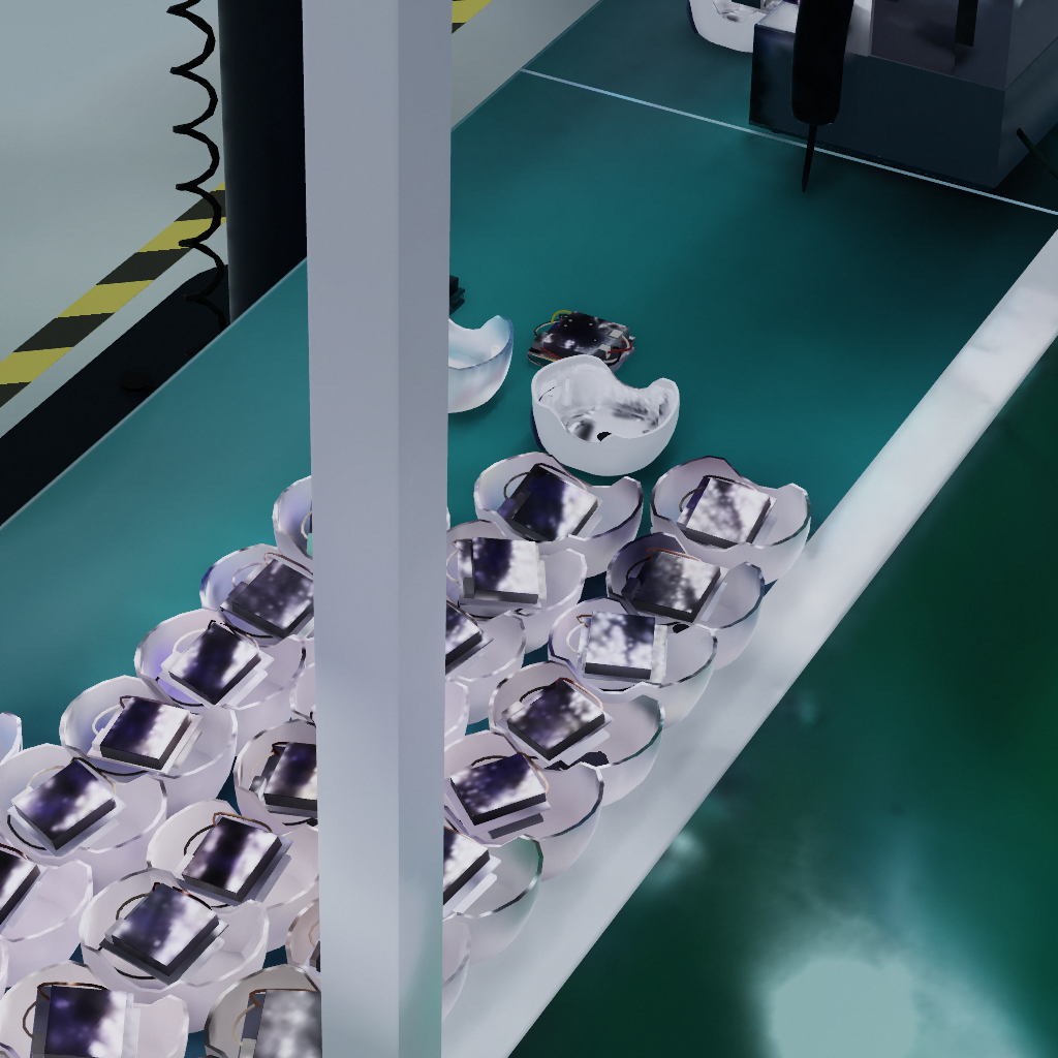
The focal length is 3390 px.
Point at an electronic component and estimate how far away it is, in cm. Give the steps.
Position in the image: (635, 667)
Edges: (560, 616), (705, 687)
Span in the image = sqrt((705 - 560)^2 + (687 - 616)^2) = 161 px
Actual span: about 9.1 cm
Distance from the camera = focal length * actual span / span in the image = 3390 * 9.1 / 161 = 191.6 cm
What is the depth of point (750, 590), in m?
1.873
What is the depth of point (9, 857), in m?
1.654
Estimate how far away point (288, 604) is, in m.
1.836
